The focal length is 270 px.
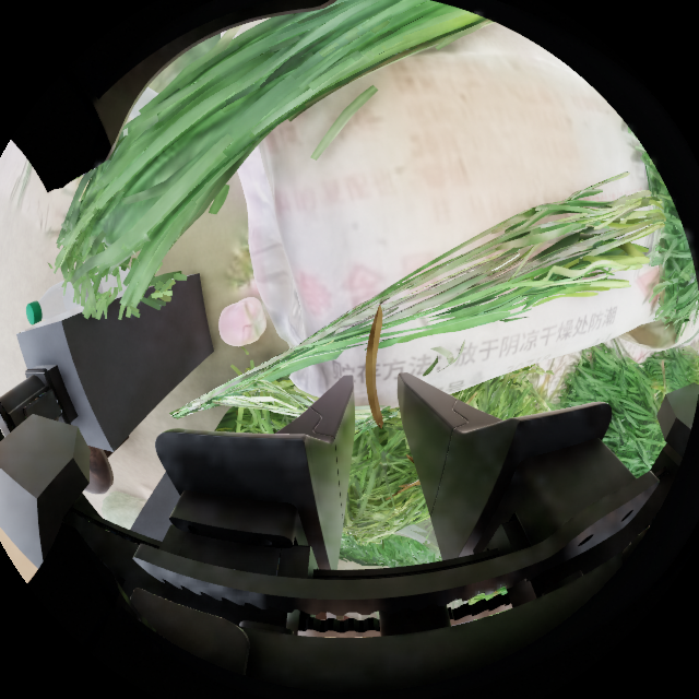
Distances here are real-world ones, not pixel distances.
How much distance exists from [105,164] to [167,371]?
27.1 centimetres

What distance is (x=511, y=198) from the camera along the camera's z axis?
0.116 m

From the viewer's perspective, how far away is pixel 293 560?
1.40 inches

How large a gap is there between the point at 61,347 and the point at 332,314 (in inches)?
9.99

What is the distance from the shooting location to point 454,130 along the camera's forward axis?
0.104 metres

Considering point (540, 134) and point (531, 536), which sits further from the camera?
point (540, 134)

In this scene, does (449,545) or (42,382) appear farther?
(42,382)

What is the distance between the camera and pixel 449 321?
0.461 feet

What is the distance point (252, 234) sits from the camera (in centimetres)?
26.4

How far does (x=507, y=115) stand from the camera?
0.096 m

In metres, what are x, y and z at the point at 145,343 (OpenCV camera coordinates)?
(-0.245, -0.007, 0.268)

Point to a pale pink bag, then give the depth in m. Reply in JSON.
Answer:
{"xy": [240, 326], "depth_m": 0.371}

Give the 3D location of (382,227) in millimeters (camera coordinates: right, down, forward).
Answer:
(17, -60, 127)

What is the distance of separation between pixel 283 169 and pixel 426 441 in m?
0.139

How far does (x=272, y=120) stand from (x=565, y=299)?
0.187 metres

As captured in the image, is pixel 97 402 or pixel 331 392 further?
pixel 97 402

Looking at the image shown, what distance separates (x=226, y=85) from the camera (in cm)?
7.9

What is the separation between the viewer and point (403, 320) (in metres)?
0.141
